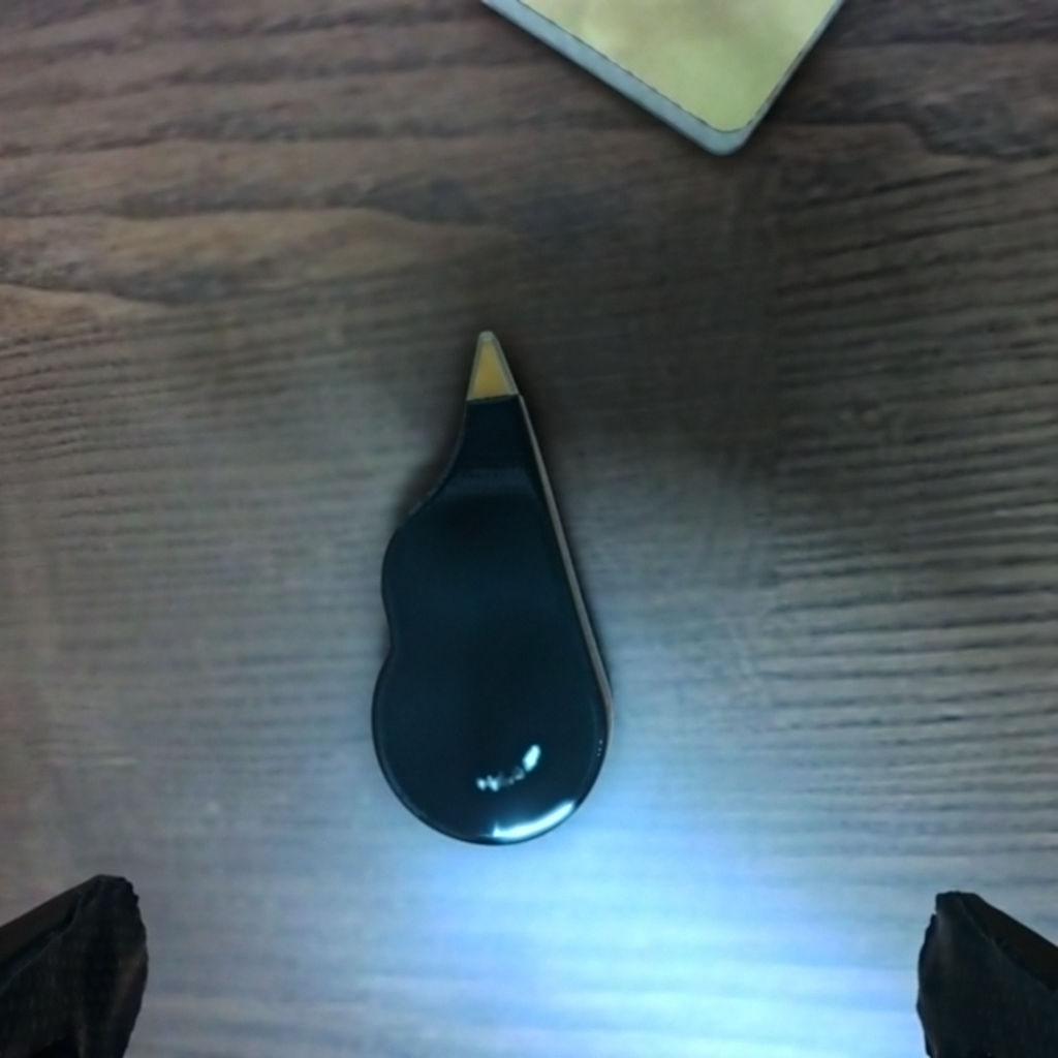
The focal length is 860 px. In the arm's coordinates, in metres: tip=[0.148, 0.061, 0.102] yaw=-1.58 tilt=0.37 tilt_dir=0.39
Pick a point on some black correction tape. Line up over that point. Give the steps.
Black correction tape: at (497, 630)
Spot straight below the gripper: (593, 744)
Offset right in the image ≈ -0.019 m
Offset up in the image ≈ 0.022 m
Image right, in the arm's axes = (cos(yaw), sin(yaw)) = (cos(-1.58), sin(-1.58)) = (-0.009, -1.000)
Image up, in the arm's axes = (-sin(yaw), cos(yaw)) = (1.000, -0.009)
Move = offset right · image right + offset up · image up = -0.019 · (-0.009, -1.000) + 0.022 · (1.000, -0.009) = (0.022, 0.019) m
Target = tip + move = (0.148, 0.061) + (0.022, 0.019) = (0.170, 0.080) m
Length of the move = √(0.022² + 0.019²) = 0.029 m
Already lined up (within 0.02 m)? 0.029 ≥ 0.02, so no
